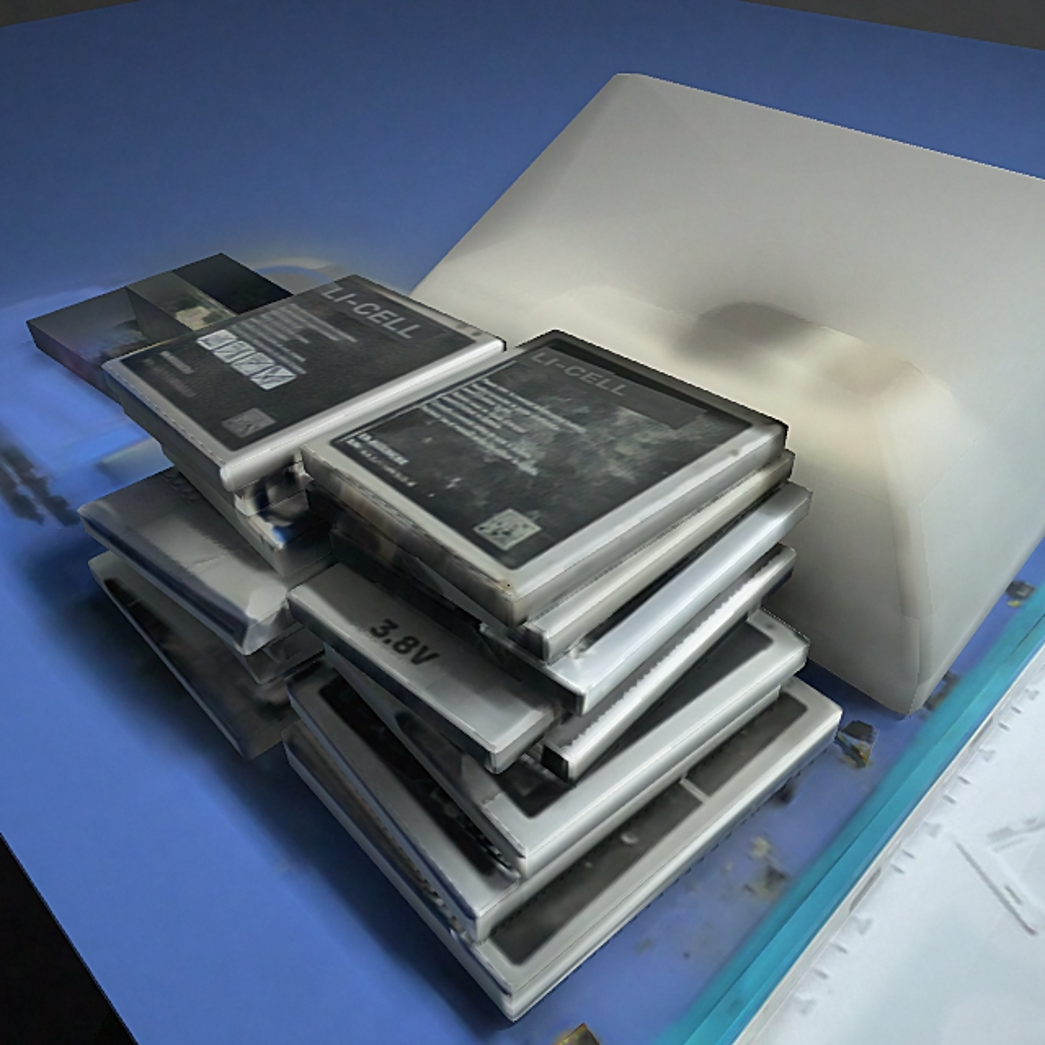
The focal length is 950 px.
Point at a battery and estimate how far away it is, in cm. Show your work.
Location: (426, 676)
Opposite edges: (398, 698), (446, 628)
Size in pixels = √((446 − 398)² + (698 − 628)²) = 85 px
Actual size ≈ 1.3 cm
Depth = focal length × actual size / size in pixels = 950 × 1.3 / 85 = 14.5 cm
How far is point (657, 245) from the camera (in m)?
0.24
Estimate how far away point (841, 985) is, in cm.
13.4
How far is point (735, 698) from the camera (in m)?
0.15
